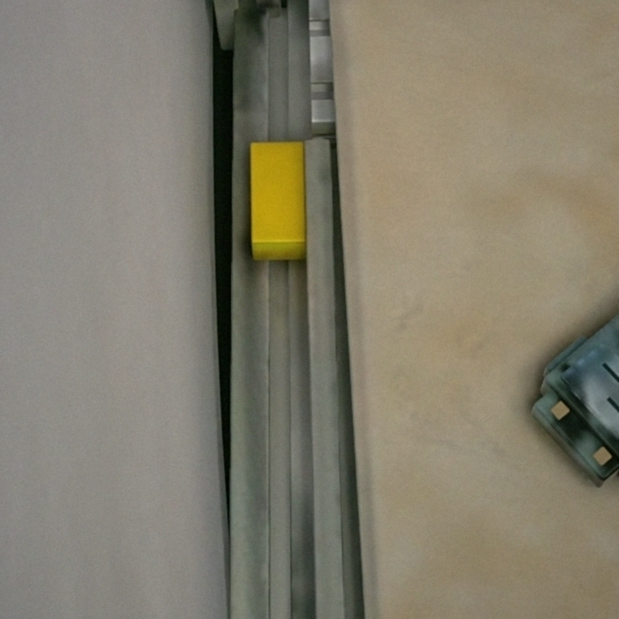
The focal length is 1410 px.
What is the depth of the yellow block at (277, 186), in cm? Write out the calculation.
Physical size ≈ 4.9 cm
Edge pixels: (277, 142), (279, 259)
Apparent size = sqrt((279 - 277)^2 + (259 - 142)^2) = 117 px
Distance from the camera = focal length * physical size / apparent size = 1410 * 4.9 / 117 = 59.1 cm
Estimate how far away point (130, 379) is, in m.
0.371
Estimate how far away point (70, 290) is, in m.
0.300
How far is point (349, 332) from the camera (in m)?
0.543
